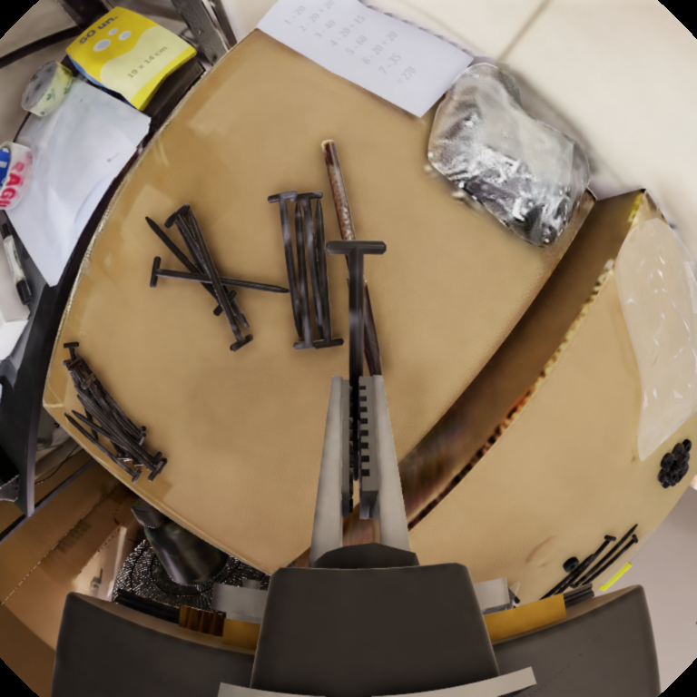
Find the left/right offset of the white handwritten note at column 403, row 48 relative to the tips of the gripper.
3.4 cm right
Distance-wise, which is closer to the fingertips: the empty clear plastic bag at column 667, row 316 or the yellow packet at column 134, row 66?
the empty clear plastic bag
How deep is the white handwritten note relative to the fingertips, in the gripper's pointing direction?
17.7 cm
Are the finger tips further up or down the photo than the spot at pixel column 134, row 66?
down
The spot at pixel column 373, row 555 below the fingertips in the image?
yes
